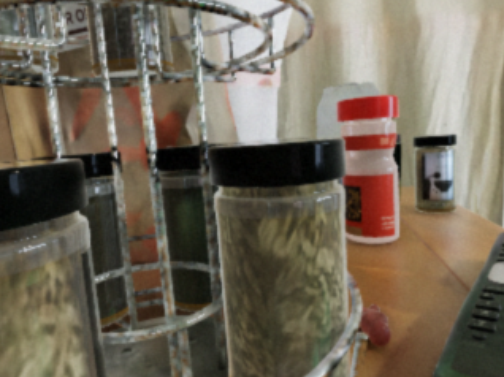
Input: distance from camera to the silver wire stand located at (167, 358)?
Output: 16.3 centimetres or so.
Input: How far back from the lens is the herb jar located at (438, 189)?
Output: 40.9 centimetres from the camera.
